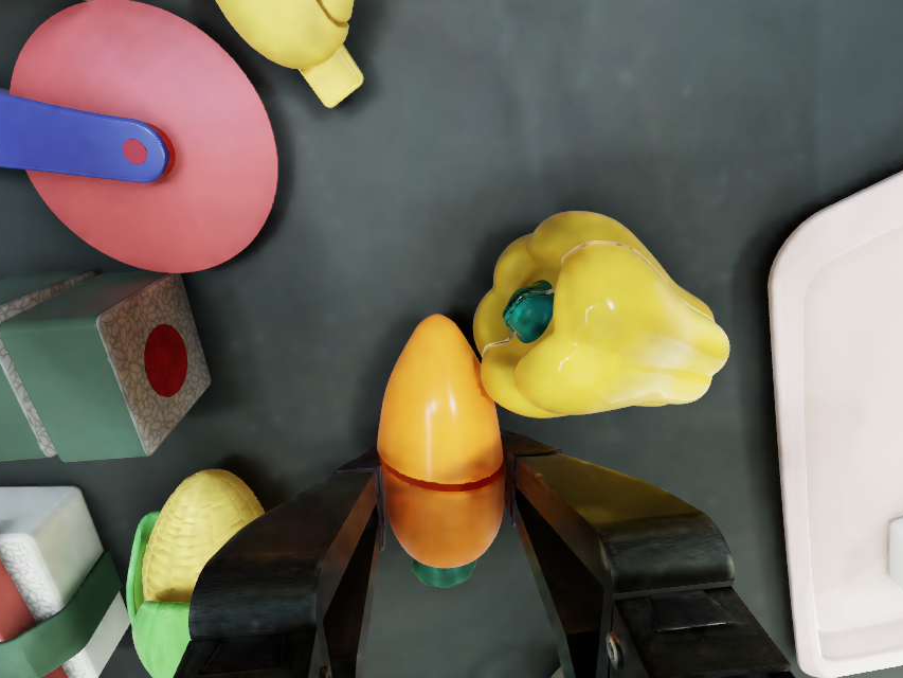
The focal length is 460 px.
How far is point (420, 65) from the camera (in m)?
0.112
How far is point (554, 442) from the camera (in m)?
0.158
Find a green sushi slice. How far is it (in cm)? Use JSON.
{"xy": [128, 336], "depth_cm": 10.5}
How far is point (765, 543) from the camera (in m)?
0.183
